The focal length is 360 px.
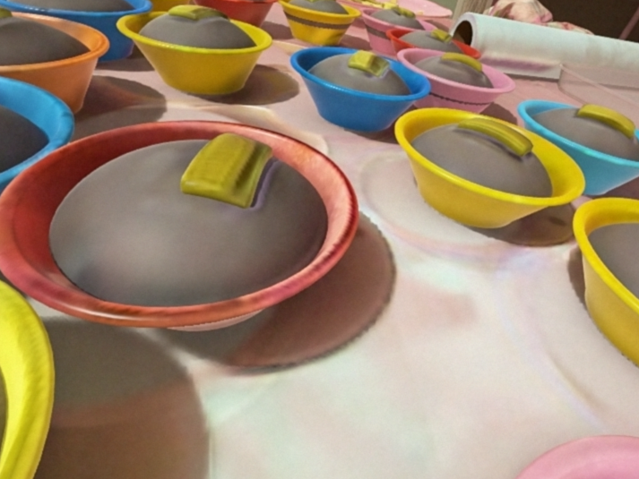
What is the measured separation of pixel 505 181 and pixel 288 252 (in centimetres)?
8.6

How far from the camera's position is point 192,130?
0.115m

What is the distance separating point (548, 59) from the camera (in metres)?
0.320

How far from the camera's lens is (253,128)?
0.117 meters

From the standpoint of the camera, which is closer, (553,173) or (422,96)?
(553,173)

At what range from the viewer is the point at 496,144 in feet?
0.414

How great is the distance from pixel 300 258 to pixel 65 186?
0.060 metres

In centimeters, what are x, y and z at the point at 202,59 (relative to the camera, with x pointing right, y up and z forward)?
(-5.6, 8.8, 17.8)

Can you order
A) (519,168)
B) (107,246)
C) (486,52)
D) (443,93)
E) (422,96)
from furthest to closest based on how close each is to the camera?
(486,52)
(443,93)
(422,96)
(519,168)
(107,246)

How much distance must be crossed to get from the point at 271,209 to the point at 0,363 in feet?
0.165

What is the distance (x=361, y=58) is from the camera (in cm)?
17.8

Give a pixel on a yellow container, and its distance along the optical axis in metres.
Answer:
[449, 192], 0.124 metres

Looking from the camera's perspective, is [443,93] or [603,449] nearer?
[603,449]

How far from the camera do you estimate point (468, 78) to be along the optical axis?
7.98 inches

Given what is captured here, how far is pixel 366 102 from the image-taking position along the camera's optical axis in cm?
16.7

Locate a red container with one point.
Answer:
[70, 221]

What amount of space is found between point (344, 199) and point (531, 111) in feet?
0.521

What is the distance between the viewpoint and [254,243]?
0.078 metres

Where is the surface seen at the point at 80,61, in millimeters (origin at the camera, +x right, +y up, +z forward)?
(-87, 67, 142)
